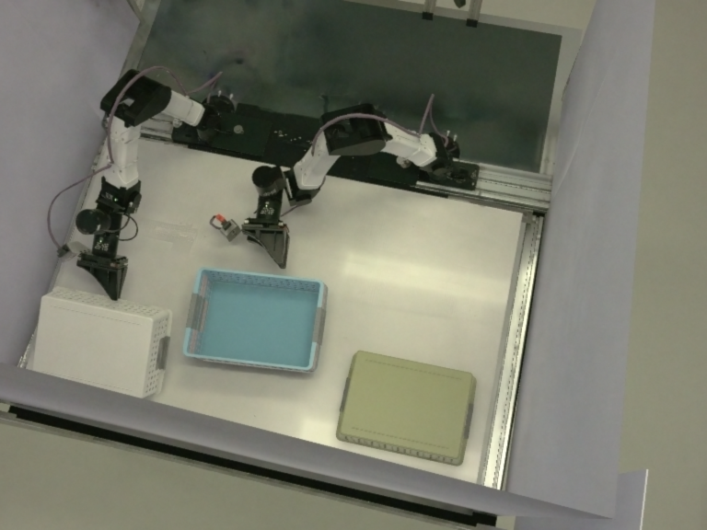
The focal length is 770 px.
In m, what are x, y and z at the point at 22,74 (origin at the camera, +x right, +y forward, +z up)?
(-0.722, 1.684, 0.417)

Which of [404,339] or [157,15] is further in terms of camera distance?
[157,15]

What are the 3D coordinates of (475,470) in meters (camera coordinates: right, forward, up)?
(0.276, 1.746, -0.465)

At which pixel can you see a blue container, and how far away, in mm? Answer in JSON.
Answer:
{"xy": [285, 340], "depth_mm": 1813}

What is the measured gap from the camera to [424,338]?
1.845 meters

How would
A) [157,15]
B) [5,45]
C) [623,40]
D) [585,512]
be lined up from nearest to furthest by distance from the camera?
[585,512]
[623,40]
[5,45]
[157,15]

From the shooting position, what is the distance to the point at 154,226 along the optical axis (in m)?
1.968

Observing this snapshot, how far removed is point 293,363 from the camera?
1.795m

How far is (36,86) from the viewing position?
1.739 m

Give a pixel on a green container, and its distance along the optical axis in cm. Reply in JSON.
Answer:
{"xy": [375, 408], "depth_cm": 171.9}

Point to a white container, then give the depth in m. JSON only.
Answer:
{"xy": [120, 337], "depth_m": 1.739}

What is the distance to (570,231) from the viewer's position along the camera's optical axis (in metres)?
1.481

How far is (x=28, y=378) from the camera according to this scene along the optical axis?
1055 millimetres

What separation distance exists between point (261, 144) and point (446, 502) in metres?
0.992

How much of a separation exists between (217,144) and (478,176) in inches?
26.63

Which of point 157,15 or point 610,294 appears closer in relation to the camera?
point 610,294

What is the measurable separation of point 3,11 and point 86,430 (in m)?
0.983

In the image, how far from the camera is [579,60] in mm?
1763

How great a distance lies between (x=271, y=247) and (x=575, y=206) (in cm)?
68.7

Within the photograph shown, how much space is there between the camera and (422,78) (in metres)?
2.053
